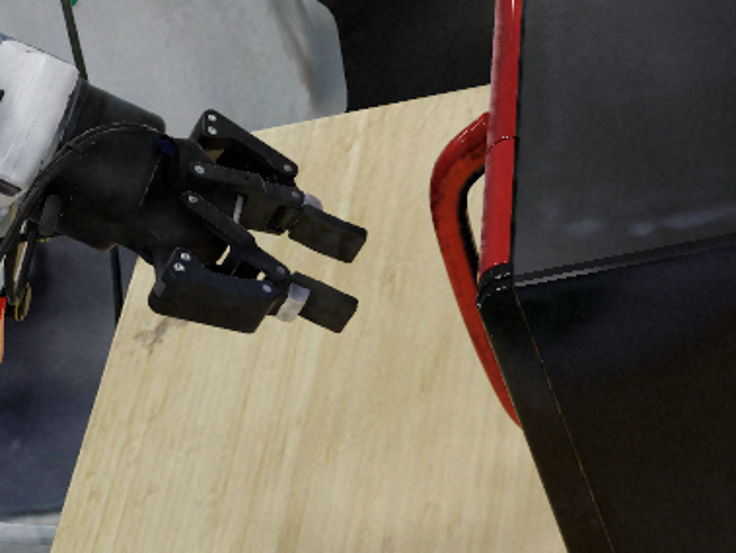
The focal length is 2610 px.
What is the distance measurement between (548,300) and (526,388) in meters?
0.055

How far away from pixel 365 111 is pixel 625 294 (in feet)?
2.243

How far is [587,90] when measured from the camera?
1.257 m

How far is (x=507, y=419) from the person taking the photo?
154.0 cm

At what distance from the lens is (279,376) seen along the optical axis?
5.390ft

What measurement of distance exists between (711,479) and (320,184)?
599 millimetres

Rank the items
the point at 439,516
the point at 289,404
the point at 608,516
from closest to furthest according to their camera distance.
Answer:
the point at 608,516
the point at 439,516
the point at 289,404

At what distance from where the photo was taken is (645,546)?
4.180 ft

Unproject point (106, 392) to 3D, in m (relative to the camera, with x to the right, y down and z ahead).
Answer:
(-0.170, 0.075, 1.692)

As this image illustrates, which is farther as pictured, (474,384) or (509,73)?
(474,384)

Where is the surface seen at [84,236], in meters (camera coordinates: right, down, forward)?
(-0.142, -0.020, 1.312)

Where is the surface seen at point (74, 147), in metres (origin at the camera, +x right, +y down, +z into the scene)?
(-0.139, -0.061, 1.235)

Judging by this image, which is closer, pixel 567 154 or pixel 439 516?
pixel 567 154

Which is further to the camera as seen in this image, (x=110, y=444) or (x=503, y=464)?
(x=110, y=444)

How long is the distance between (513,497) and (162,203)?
0.994 ft

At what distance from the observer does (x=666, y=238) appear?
1157mm

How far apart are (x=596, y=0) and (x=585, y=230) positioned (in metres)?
0.178

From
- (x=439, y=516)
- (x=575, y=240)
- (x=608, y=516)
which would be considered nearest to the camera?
(x=575, y=240)

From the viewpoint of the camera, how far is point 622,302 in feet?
3.840

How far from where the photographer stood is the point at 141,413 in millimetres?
1663

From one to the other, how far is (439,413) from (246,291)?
0.981 feet

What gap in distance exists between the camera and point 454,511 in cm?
149.8

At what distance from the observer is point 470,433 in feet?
5.061
